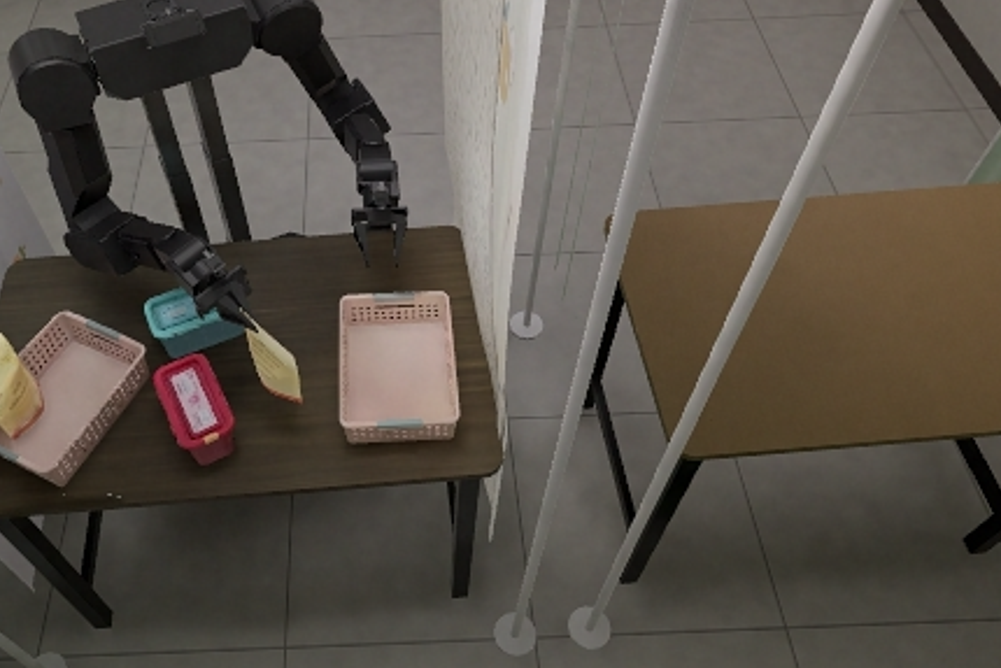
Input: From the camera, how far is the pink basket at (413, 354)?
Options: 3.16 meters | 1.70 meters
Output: 1.70 meters
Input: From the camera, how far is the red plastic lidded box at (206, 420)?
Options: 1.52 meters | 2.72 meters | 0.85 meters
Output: 1.52 meters
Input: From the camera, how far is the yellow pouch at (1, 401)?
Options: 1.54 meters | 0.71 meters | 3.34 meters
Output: 1.54 meters
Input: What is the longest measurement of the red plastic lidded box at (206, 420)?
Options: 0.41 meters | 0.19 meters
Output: 0.19 meters
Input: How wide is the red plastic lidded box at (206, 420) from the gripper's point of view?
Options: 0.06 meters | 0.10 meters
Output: 0.10 meters
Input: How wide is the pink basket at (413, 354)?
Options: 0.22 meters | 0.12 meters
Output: 0.22 meters
